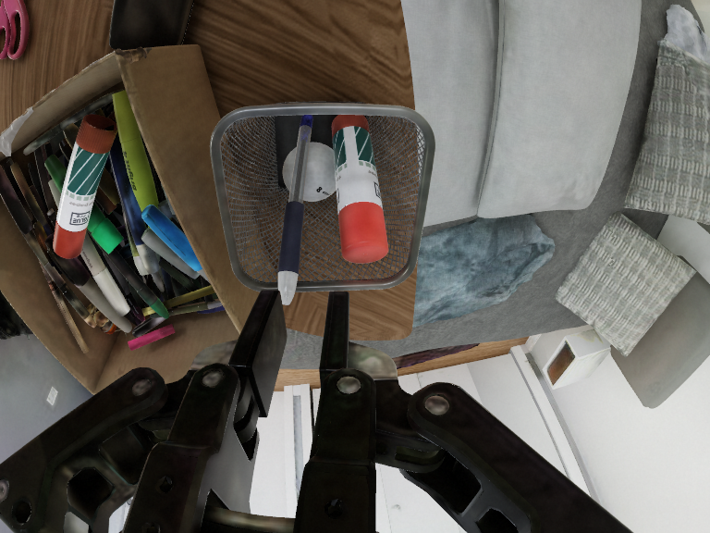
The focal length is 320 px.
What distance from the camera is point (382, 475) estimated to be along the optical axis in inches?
65.30

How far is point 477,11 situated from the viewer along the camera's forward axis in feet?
1.35

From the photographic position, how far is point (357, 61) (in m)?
0.20

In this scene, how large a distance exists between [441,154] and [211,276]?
54.1 centimetres

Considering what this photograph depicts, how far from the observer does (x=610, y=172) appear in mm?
747

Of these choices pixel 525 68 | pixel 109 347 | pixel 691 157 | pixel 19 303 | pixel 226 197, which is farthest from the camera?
pixel 691 157

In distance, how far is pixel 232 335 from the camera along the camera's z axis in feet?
0.90

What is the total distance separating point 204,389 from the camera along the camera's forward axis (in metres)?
0.06

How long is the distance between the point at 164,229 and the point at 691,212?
3.692 feet

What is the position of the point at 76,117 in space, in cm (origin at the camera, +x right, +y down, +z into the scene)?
(-19.3, -10.3, 14.9)

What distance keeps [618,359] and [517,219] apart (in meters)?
1.02

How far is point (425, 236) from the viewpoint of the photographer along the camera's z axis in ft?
2.90

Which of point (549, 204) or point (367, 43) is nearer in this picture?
point (367, 43)

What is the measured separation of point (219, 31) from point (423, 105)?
16.80 inches

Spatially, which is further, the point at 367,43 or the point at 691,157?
the point at 691,157

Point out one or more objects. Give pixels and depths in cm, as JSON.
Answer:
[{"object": "grey cushion", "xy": [586, 45], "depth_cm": 34.8}, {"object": "dark blue pen", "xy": [289, 258], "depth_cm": 16.7}, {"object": "wire basket", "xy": [289, 126], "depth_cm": 22.0}]

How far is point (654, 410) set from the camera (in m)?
1.02

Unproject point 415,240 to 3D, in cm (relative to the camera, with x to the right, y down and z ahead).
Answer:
(3.1, -1.3, 16.2)
